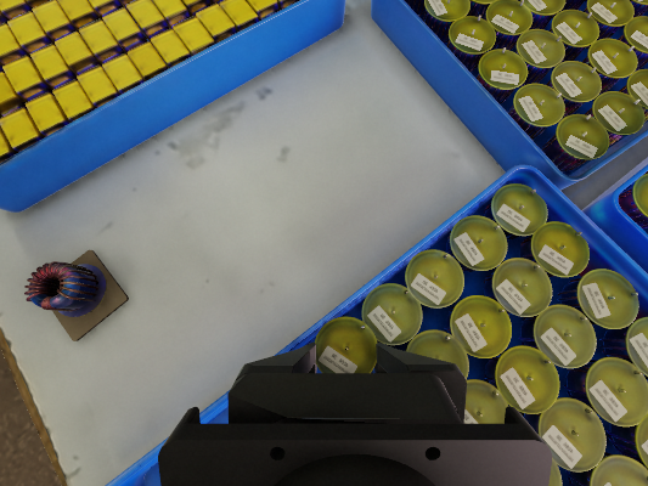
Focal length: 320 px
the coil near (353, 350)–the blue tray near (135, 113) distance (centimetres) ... 22.0
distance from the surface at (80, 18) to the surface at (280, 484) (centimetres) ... 32.2
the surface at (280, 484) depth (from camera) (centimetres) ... 8.3
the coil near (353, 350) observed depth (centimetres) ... 17.7
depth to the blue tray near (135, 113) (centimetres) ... 23.3
